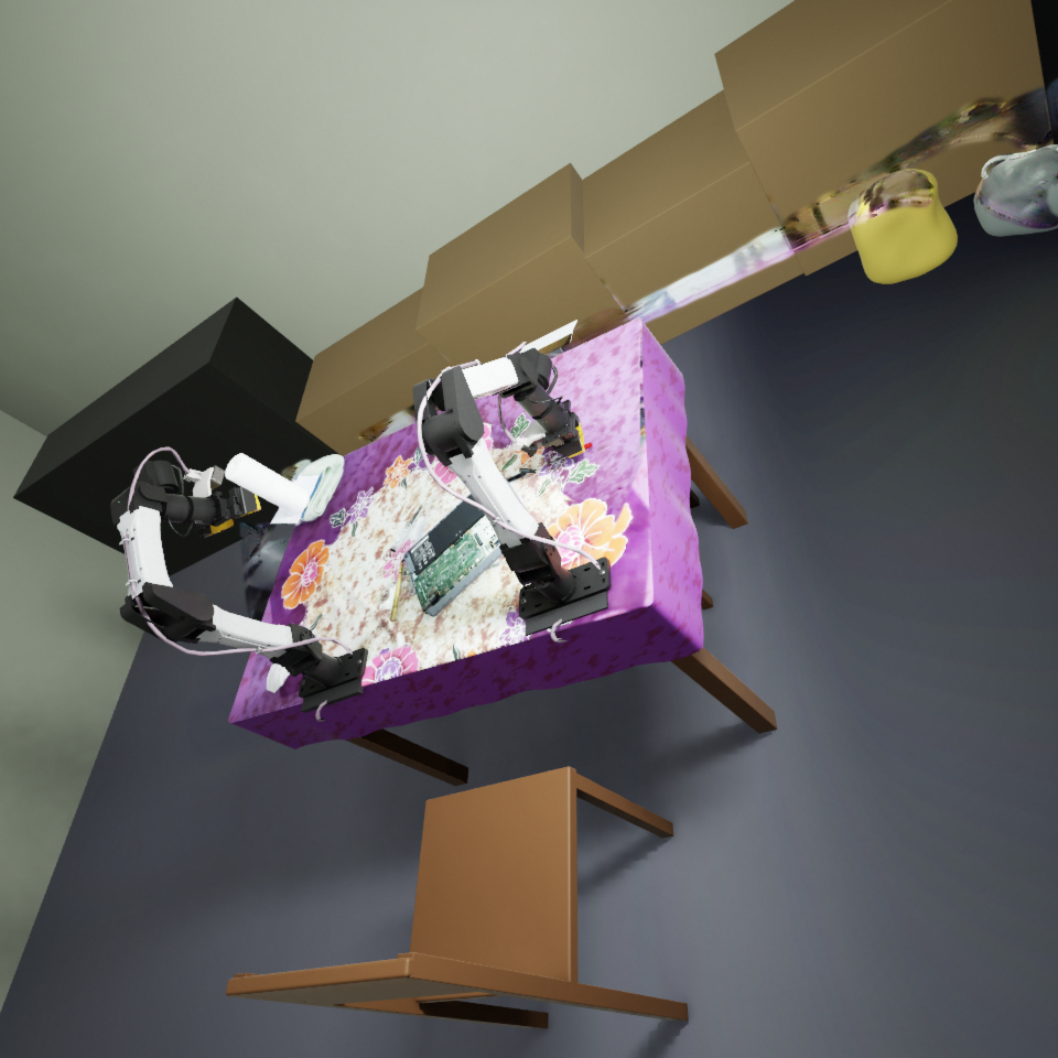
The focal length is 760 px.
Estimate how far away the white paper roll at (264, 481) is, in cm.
194.3
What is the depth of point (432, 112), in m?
2.741
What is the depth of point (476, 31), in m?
2.534
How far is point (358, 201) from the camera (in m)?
3.008
